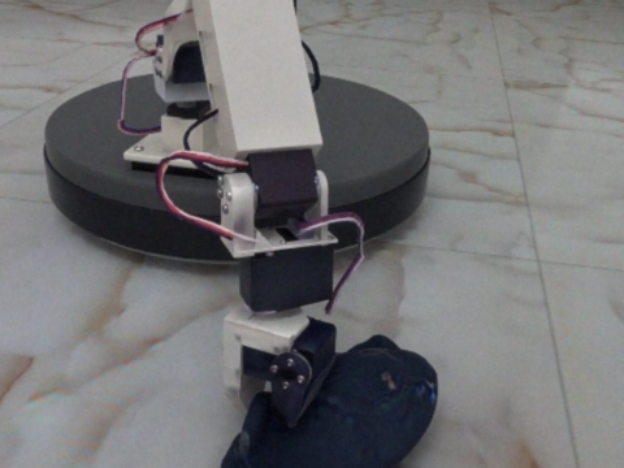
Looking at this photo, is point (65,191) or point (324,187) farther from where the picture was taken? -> point (65,191)
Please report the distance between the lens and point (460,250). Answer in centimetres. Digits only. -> 61.7
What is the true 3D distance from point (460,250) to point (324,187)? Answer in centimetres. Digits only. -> 28.7
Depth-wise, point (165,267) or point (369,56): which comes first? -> point (165,267)
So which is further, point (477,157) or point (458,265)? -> point (477,157)
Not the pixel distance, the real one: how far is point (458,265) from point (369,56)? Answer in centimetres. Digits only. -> 72.3
